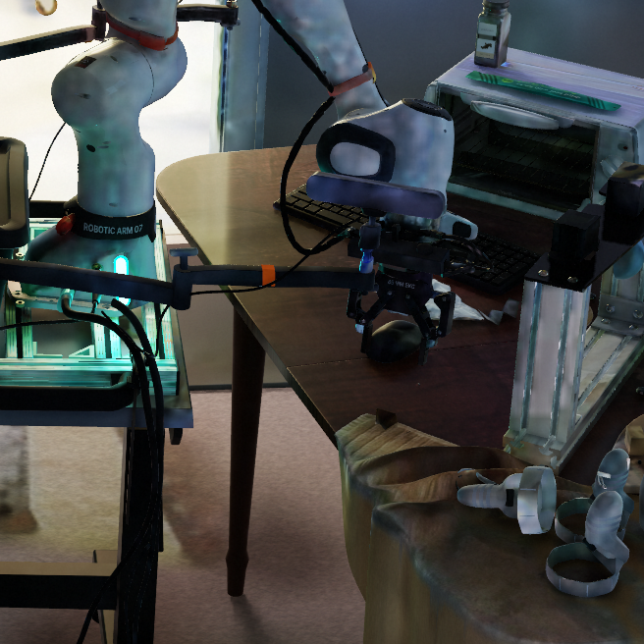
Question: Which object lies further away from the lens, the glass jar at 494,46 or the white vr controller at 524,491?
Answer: The glass jar

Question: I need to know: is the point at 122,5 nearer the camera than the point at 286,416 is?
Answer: Yes

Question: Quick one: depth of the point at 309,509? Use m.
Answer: Around 4.85 metres

